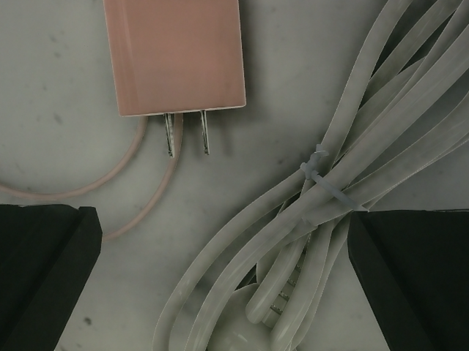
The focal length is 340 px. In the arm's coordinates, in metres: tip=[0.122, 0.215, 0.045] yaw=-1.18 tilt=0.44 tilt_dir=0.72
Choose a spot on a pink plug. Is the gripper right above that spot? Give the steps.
Pink plug: pixel (201, 35)
Spot straight below the gripper: (246, 168)
Offset right in the picture ~ -0.010 m
Offset up in the picture ~ 0.045 m
Picture right, in the arm's axes = (cos(yaw), sin(yaw)) = (cos(-1.18), sin(-1.18)) = (0.381, -0.925)
Picture up, in the arm's axes = (-sin(yaw), cos(yaw)) = (0.925, 0.381)
Move = offset right * picture right + offset up * picture up = -0.010 * (0.381, -0.925) + 0.045 * (0.925, 0.381) = (0.038, 0.026) m
Goal = tip + move = (0.122, 0.215) + (0.038, 0.026) = (0.160, 0.241) m
Distance to move = sqrt(0.038**2 + 0.026**2) = 0.046 m
Lined up (within 0.02 m)? 0.046 >= 0.02, so no
